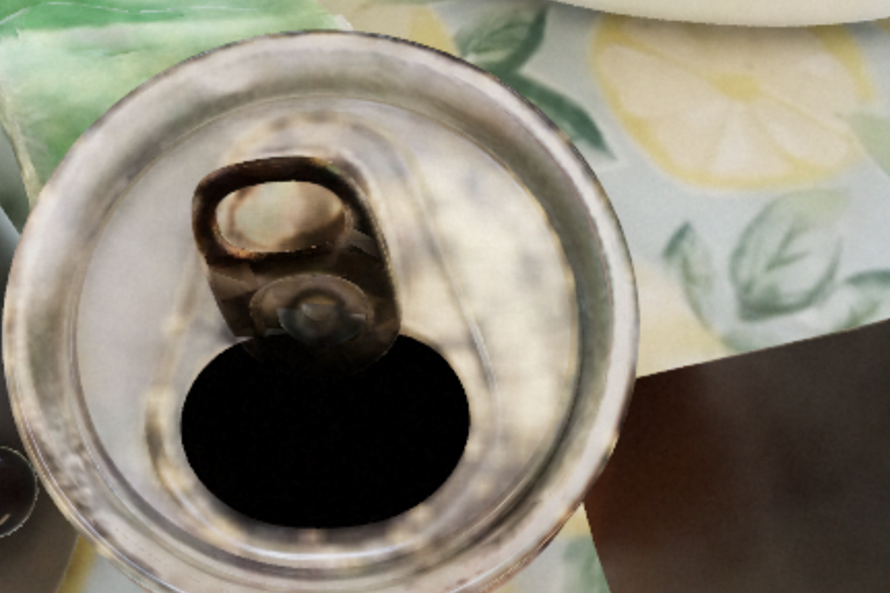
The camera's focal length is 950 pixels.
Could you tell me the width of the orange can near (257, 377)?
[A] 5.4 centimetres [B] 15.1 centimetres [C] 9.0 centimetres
A
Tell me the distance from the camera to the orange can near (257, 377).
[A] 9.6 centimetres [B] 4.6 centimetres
A
